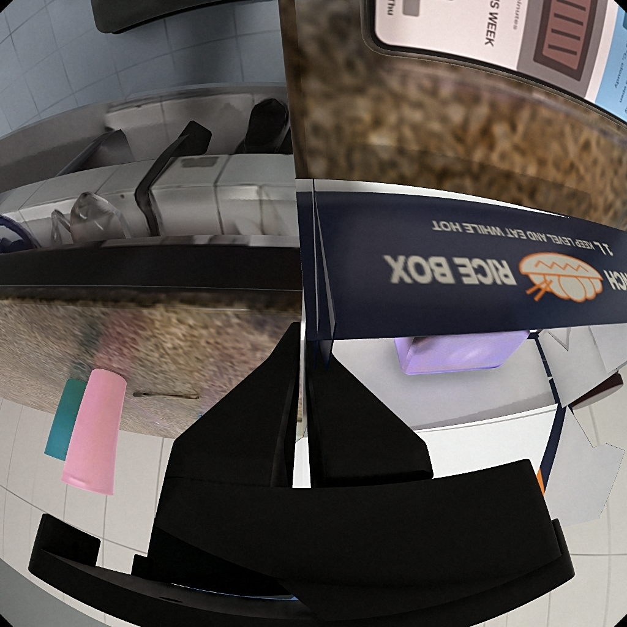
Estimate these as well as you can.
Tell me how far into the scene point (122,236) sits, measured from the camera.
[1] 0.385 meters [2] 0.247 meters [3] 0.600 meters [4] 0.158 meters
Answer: 1
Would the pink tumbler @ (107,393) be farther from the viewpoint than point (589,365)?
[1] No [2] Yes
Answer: 2
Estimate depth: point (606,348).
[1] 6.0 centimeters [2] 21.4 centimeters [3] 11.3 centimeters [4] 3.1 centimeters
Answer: 3
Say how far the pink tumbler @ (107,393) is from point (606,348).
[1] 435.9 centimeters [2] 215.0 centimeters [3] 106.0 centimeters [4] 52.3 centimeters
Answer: 4
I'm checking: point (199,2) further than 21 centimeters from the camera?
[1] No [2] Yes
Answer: 2
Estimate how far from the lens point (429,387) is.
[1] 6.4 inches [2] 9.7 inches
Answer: 1
